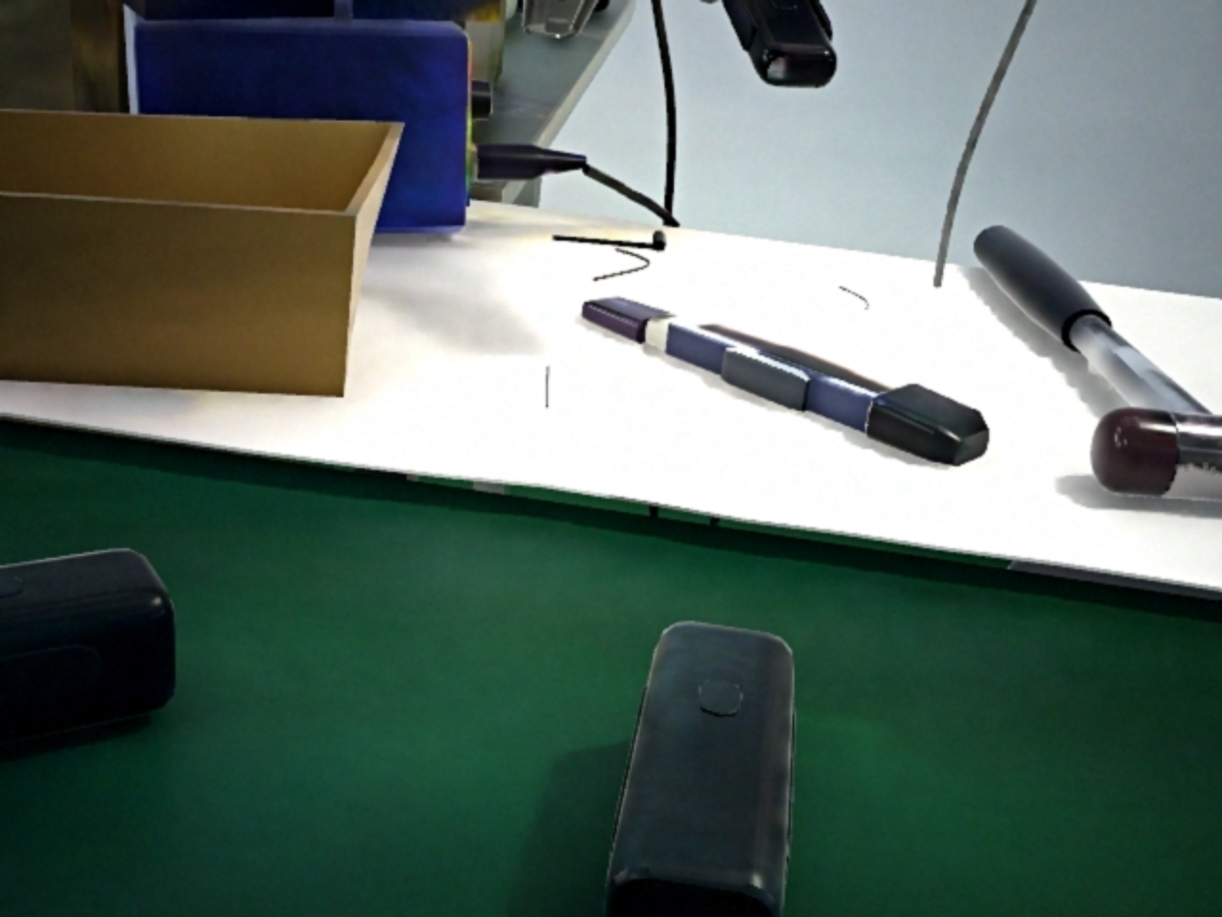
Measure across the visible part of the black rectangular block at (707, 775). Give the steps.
Actual size ≈ 3.3 cm
Edge pixels: (626, 766), (794, 785)
Size in pixels = √((794 − 626)² + (785 − 766)²) = 169 px
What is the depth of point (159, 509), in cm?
46.2
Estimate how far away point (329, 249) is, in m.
0.503
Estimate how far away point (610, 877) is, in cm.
28.1
